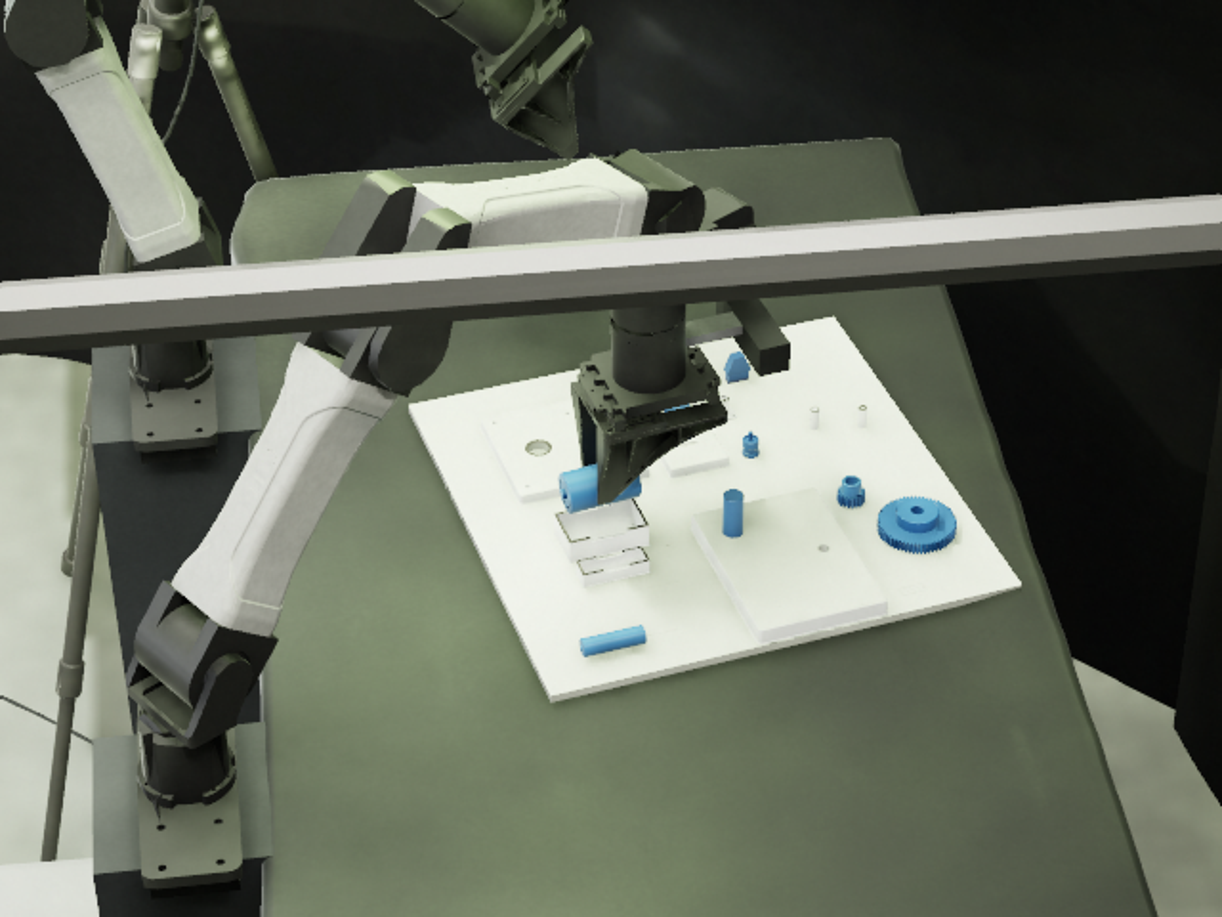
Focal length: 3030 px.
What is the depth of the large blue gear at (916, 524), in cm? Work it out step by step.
True span: about 6.3 cm
Edge pixels: (876, 524), (956, 524)
Span in pixels = 956 - 876 = 80 px
Depth = focal length * true span / span in pixels = 3030 * 6.3 / 80 = 238.6 cm
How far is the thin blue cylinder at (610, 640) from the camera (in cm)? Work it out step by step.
True span: about 5.0 cm
Edge pixels: (580, 648), (645, 633)
Span in pixels = sqrt((645 - 580)^2 + (648 - 633)^2) = 67 px
Depth = focal length * true span / span in pixels = 3030 * 5.0 / 67 = 226.1 cm
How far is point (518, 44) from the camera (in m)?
2.377
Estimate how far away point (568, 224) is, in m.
2.133
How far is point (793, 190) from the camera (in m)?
2.803
